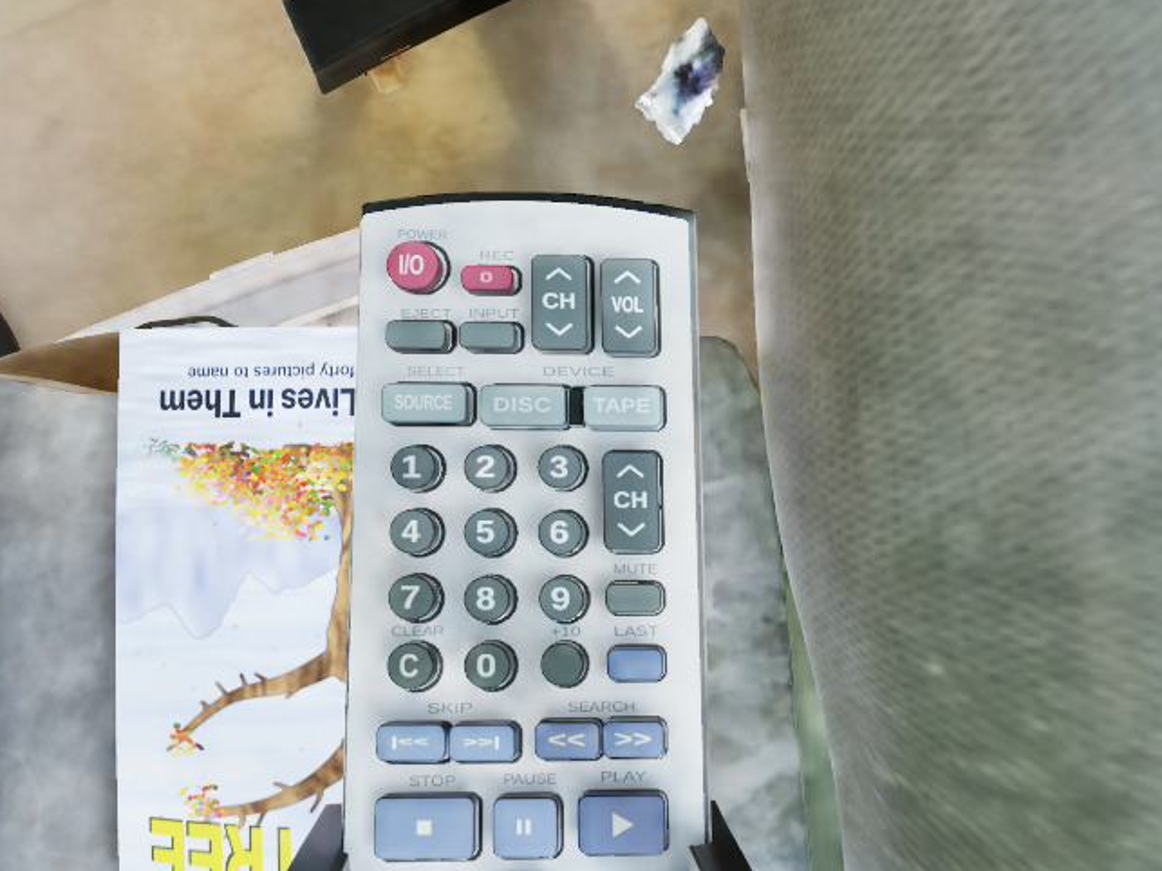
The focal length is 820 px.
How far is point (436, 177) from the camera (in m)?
0.81
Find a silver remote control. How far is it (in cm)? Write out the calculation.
Location: (588, 318)
Opposite edges: (346, 640), (706, 640)
Size in the image = 706 − 346 = 360 px
Physical size ≈ 5.0 cm
Distance = focal length × physical size ÷ size in the image = 820 × 5.0 ÷ 360 = 11.4 cm
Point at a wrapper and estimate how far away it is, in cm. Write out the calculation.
Location: (687, 67)
Opposite edges: (657, 129), (714, 36)
Size in the image = √((714 − 657)² + (129 − 36)²) = 109 px
Physical size ≈ 10.2 cm
Distance = focal length × physical size ÷ size in the image = 820 × 10.2 ÷ 109 = 76.7 cm
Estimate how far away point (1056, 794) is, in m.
0.14
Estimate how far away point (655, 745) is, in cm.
11.0
